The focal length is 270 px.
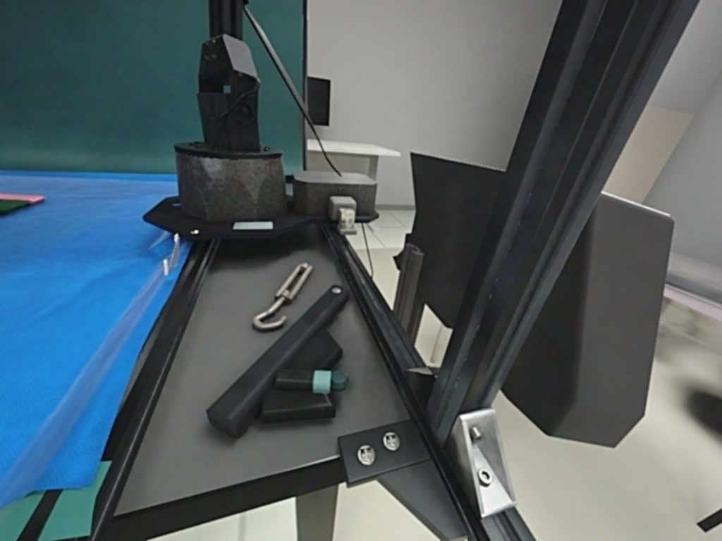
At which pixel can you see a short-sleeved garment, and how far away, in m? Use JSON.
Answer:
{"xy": [26, 201], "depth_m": 0.413}

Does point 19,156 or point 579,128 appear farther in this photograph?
point 19,156

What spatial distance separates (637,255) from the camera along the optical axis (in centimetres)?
9.6

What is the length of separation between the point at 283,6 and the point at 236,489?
81.8cm

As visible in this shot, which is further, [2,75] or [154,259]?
[2,75]

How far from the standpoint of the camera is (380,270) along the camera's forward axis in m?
1.908

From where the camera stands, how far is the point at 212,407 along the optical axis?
14.6cm

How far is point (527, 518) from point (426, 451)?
3.001ft

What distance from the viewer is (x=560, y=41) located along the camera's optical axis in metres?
0.071

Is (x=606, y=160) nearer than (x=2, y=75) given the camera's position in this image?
Yes

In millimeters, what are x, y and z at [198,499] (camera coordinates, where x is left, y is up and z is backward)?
(77, -109, -127)

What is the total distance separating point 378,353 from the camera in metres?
0.218

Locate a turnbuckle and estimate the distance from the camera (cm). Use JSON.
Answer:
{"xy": [304, 269], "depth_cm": 31.5}

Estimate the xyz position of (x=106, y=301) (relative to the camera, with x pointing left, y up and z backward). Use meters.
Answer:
(0.228, -0.028, -0.240)

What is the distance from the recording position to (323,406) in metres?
0.159

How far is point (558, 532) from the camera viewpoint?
71.0 centimetres

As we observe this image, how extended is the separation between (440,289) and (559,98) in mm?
123

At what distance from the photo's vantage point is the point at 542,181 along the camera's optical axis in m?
0.078

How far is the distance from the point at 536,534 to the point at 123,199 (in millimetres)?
1229
